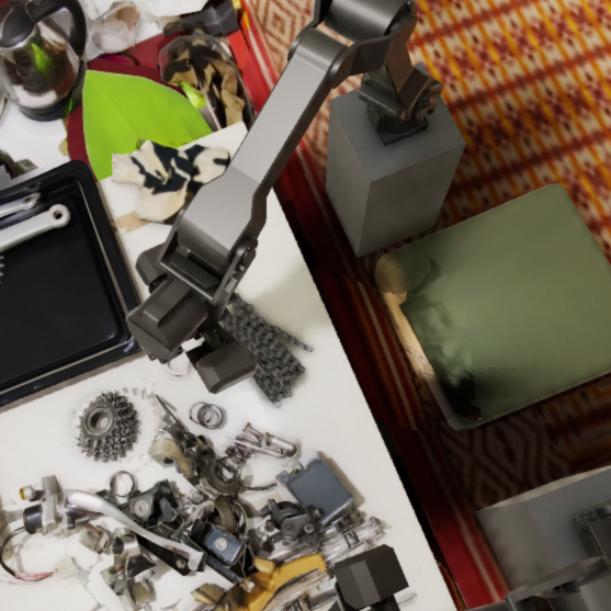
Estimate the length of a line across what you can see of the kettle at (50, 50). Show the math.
Real size ≈ 18.2 cm
Edge pixels: (0, 77), (86, 31)
Size in pixels = √((86 - 0)² + (77 - 31)²) = 98 px
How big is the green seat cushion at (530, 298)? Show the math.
Real size ≈ 32.9 cm
Edge pixels: (411, 350), (610, 265)
Size in pixels = √((610 - 411)² + (350 - 265)²) = 216 px
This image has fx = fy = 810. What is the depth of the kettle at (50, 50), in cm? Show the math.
Distance from the camera = focal length × real size / size in pixels = 810 × 18.2 / 98 = 150.4 cm
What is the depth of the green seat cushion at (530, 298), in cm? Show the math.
Distance from the camera = focal length × real size / size in pixels = 810 × 32.9 / 216 = 123.4 cm
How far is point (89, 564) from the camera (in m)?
1.03
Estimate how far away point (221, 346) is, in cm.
90.9
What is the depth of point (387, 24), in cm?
73.3
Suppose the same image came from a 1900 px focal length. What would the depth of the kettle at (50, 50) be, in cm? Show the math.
Distance from the camera = focal length × real size / size in pixels = 1900 × 18.2 / 98 = 352.9 cm
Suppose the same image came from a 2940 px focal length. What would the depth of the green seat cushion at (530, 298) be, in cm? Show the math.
Distance from the camera = focal length × real size / size in pixels = 2940 × 32.9 / 216 = 447.8 cm
